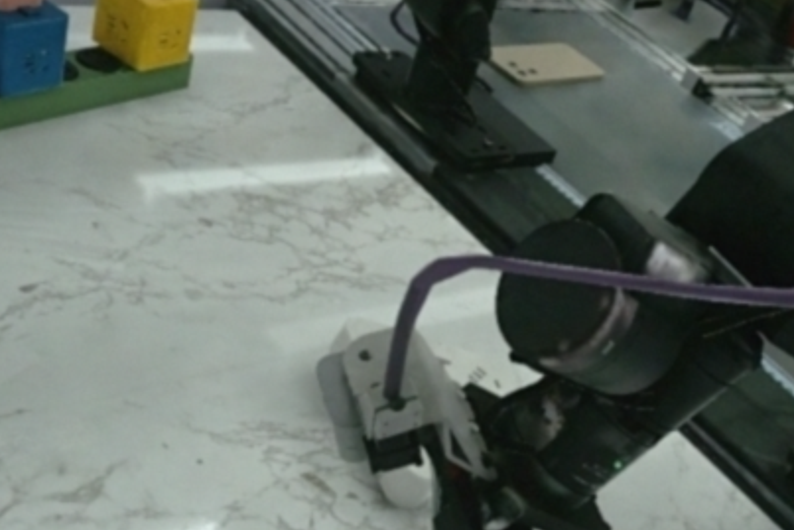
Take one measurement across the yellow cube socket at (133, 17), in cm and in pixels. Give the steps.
True size ~ 7.9 cm
Edge pixels: (94, 13), (192, 25)
Size in the image = sqrt((192 - 94)**2 + (25 - 13)**2) = 99 px
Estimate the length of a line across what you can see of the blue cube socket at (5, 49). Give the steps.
True size ~ 6.3 cm
Edge pixels: (1, 96), (10, 10)
Size in the image = sqrt((10 - 1)**2 + (96 - 10)**2) = 86 px
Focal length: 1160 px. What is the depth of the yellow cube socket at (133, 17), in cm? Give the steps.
Depth = focal length * true size / size in the image = 1160 * 7.9 / 99 = 92.6 cm
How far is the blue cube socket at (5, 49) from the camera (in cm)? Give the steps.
Depth = focal length * true size / size in the image = 1160 * 6.3 / 86 = 85.0 cm
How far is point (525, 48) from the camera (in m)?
1.372
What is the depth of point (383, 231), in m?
0.970
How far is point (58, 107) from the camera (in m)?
0.926
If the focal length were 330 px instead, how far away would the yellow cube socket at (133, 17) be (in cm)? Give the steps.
Depth = focal length * true size / size in the image = 330 * 7.9 / 99 = 26.3 cm
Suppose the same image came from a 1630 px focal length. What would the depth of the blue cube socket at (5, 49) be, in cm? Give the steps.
Depth = focal length * true size / size in the image = 1630 * 6.3 / 86 = 119.4 cm
